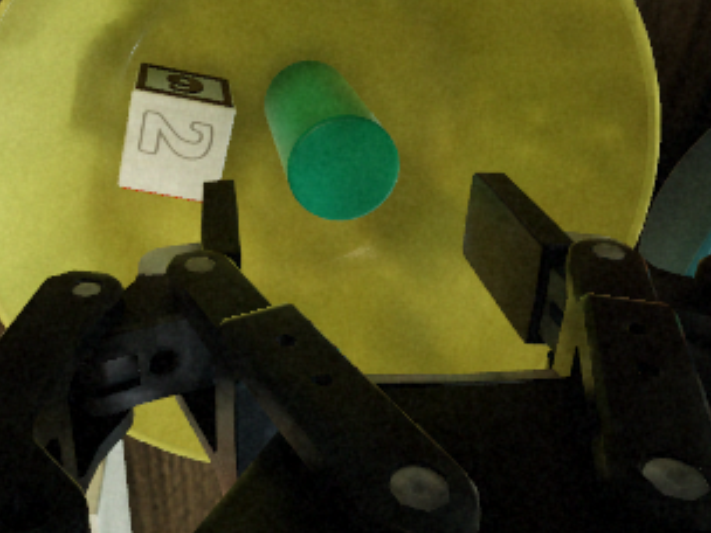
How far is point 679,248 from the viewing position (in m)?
0.231

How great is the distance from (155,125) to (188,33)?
3.8cm

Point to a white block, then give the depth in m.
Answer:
(197, 122), 0.198 m

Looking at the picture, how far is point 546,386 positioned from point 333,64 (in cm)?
15.2

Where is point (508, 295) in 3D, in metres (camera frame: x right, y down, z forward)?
(0.029, 0.005, 0.154)

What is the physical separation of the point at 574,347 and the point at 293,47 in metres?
0.146

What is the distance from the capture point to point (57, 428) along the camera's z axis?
0.307 feet

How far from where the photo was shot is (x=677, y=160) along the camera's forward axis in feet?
0.909

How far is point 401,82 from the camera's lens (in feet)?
0.779

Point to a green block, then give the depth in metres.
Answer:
(359,169), 0.183 metres

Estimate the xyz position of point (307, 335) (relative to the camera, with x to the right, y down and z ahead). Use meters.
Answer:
(-0.007, 0.009, 0.097)

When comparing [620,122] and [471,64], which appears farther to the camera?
[471,64]

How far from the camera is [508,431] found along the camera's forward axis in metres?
0.095

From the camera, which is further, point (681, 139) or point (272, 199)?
point (681, 139)

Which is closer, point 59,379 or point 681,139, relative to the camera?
point 59,379

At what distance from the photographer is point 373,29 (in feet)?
0.744

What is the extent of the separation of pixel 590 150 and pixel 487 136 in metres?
0.037

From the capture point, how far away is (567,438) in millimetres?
95

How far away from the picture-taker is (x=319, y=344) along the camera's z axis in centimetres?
9.5
